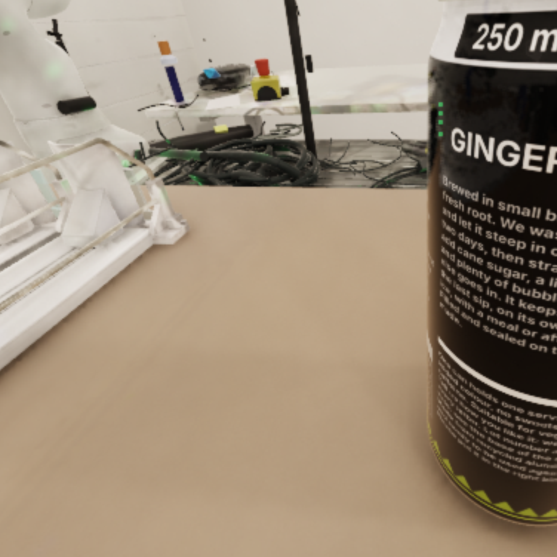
- the spot at pixel column 366, row 350 depth from viewpoint (centimeters): 17.0
- the spot at pixel column 545, row 67 depth from viewpoint (centimeters): 3.7
- the spot at pixel column 445, row 310 depth from viewpoint (centimeters): 7.9
- the spot at pixel column 153, row 535 depth from viewpoint (centimeters): 14.0
- the spot at pixel column 402, row 280 depth from viewpoint (centimeters): 20.1
- the spot at pixel column 495, row 402 depth from viewpoint (centimeters): 7.7
- the spot at pixel column 495, row 402 distance from the spot at pixel column 153, row 535 (centimeters): 11.3
- the spot at pixel column 297, row 37 distance to camera (centimeters): 60.4
